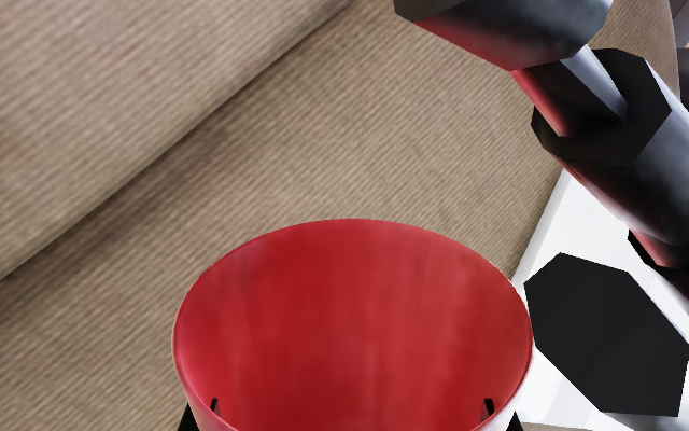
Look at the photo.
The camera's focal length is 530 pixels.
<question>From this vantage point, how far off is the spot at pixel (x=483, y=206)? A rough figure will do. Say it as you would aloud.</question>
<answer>twenty-nine centimetres</answer>
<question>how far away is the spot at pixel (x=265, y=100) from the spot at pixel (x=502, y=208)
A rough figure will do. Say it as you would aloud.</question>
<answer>fifteen centimetres</answer>
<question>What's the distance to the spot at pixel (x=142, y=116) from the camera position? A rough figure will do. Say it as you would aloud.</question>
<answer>nineteen centimetres</answer>
